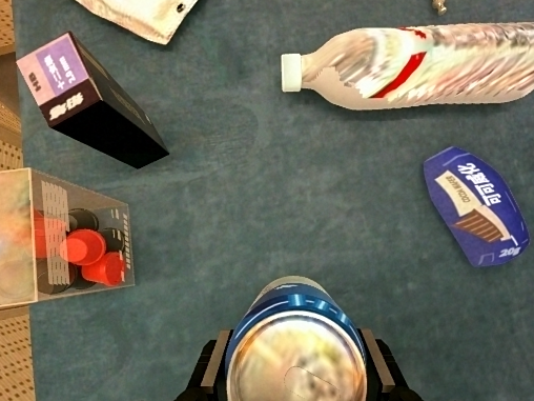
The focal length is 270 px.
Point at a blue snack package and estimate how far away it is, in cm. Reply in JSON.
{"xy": [495, 209], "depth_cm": 25.3}
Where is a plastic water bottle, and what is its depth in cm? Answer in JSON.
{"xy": [387, 60], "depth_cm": 22.4}
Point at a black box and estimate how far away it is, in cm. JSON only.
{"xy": [75, 92], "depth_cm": 17.3}
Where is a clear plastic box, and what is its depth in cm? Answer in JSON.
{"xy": [56, 255], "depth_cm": 17.6}
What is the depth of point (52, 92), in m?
0.17
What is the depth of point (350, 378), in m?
0.11
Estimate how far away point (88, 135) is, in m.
0.20
